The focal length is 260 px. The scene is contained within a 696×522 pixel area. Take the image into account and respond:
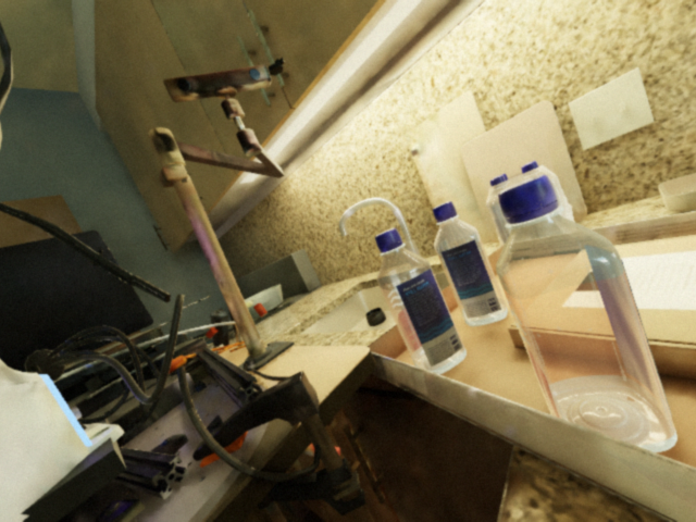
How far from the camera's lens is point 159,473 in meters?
0.217

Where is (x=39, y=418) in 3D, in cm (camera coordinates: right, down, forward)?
(-24.1, 12.5, 22.7)

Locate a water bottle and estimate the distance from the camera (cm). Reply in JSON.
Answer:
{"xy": [467, 288], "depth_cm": 35.0}

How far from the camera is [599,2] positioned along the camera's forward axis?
49.3 centimetres

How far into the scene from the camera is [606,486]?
141 mm

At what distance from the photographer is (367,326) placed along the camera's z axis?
0.972 meters

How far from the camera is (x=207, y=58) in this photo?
908 millimetres

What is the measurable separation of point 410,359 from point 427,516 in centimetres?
42.2

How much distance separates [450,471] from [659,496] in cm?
38.6

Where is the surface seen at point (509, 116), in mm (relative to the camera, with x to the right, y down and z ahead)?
(426, -374, 653)

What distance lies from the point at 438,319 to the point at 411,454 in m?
0.348

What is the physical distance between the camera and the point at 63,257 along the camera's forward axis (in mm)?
540

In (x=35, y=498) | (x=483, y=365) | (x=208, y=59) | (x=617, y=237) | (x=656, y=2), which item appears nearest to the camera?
(x=35, y=498)

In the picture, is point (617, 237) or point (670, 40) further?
point (670, 40)

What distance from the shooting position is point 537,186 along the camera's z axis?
14.4 centimetres

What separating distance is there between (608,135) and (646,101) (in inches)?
2.93

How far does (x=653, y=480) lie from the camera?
119 mm

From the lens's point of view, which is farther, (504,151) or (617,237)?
(504,151)
